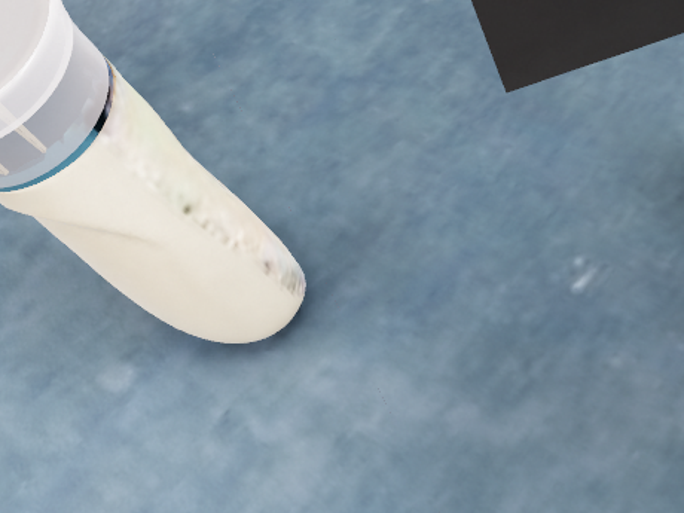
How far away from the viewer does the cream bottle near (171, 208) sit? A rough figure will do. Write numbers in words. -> Twenty-nine centimetres.
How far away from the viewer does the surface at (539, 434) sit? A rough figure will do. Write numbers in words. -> Twenty-nine centimetres.
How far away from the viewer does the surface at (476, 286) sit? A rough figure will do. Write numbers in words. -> Thirty-three centimetres.
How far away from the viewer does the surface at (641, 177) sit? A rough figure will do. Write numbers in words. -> Thirty-two centimetres.
